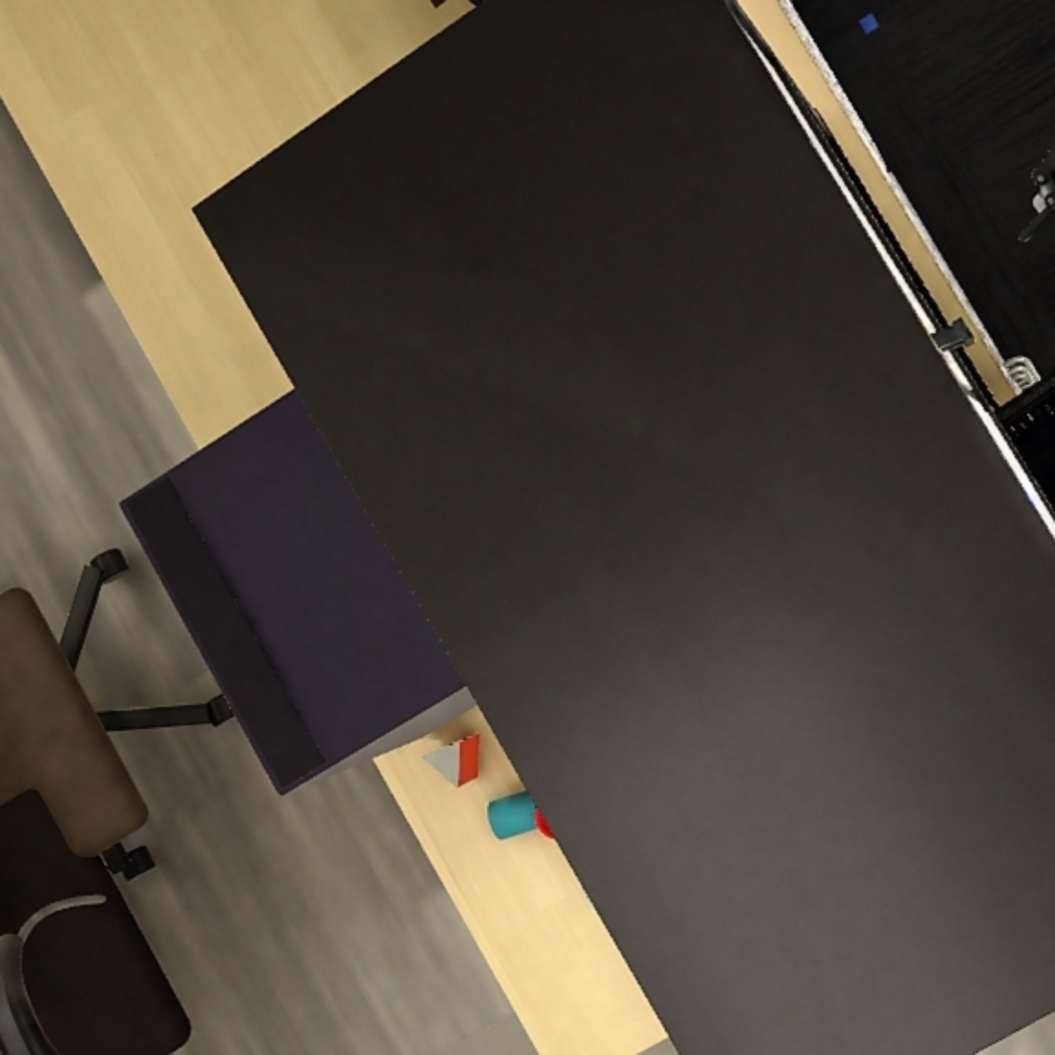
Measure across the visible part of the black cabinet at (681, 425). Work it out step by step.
True size ≈ 76.3 cm
Edge pixels: (450, 24), (1028, 1025)
Apparent size = sqrt((1028 - 450)^2 + (1025 - 24)^2) = 1156 px
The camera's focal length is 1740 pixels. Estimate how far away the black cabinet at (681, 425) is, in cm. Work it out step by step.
Distance from the camera = focal length * true size / apparent size = 1740 * 76.3 / 1156 = 114.8 cm
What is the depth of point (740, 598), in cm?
114.9
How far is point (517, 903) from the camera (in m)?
2.00
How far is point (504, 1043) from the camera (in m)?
2.92
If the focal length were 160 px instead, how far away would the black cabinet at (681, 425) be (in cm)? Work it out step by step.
Distance from the camera = focal length * true size / apparent size = 160 * 76.3 / 1156 = 10.6 cm
